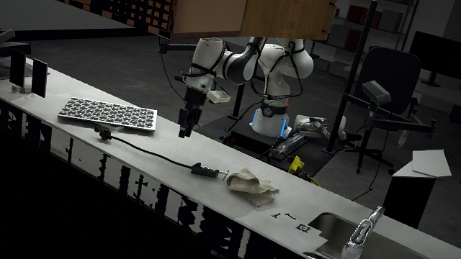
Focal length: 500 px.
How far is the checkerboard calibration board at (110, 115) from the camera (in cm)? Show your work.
Actual size ≈ 37.0 cm
Edge pixels: (62, 108), (155, 123)
Apparent size = √((155 − 62)² + (123 − 108)²) = 94 px
Depth = focal length × actual size / apparent size = 500 × 37.0 / 94 = 196.8 cm
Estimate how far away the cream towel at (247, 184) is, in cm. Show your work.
Actual size ≈ 15.9 cm
Edge pixels: (231, 174), (272, 199)
Apparent size = √((272 − 231)² + (199 − 174)²) = 48 px
Depth = focal length × actual size / apparent size = 500 × 15.9 / 48 = 165.6 cm
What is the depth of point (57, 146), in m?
1.635
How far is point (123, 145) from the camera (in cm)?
182.6
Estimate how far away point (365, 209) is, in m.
1.735
